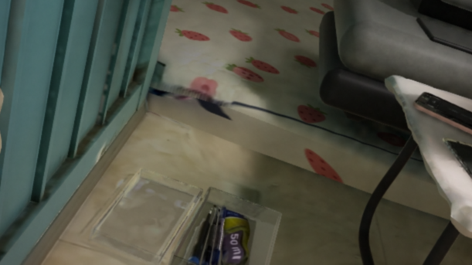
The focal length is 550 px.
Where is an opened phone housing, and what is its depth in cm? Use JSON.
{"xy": [436, 107], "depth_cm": 73.4}
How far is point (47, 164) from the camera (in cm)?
56.5
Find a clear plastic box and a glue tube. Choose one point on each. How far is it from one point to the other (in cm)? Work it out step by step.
Clear plastic box: pixel (151, 211), depth ≈ 74.2 cm
Glue tube: pixel (237, 254), depth ≈ 69.3 cm
Difference in the image plane ≈ 12.8 cm
Depth difference = 74.2 − 69.3 = 4.9 cm
Straight-line distance = √(difference in the image plane² + depth difference²) = √(12.8² + 4.9²) = 13.7 cm
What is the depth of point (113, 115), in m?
0.792
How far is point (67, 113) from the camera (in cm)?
61.2
